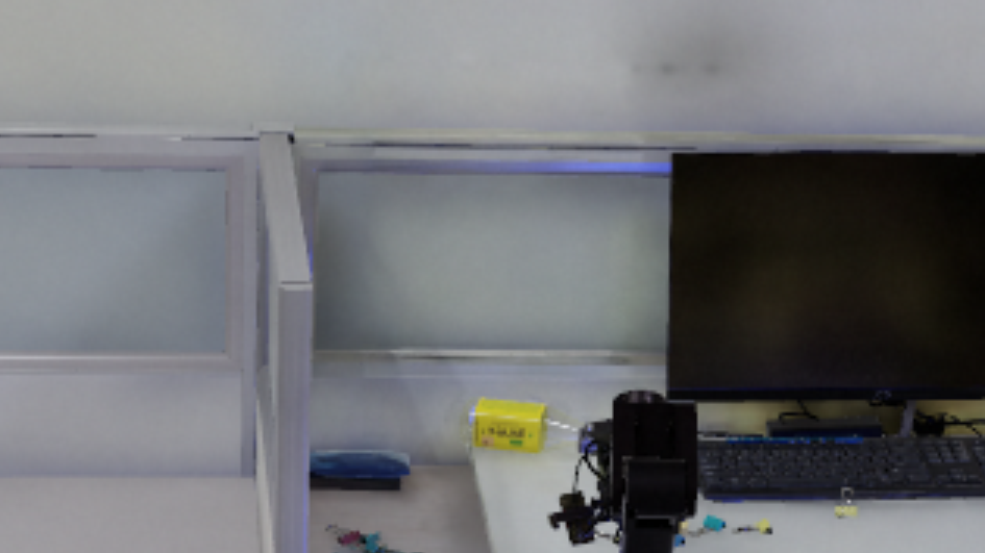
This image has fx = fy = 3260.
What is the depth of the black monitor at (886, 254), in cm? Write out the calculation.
True span ≈ 31.5 cm
Opposite edges: (886, 153), (886, 399)
Apparent span = 399 - 153 = 246 px
Distance = focal length × true span / apparent span = 3260 × 31.5 / 246 = 417.4 cm
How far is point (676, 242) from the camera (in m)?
4.030
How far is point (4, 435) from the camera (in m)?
4.094
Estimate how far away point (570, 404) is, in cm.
417.8
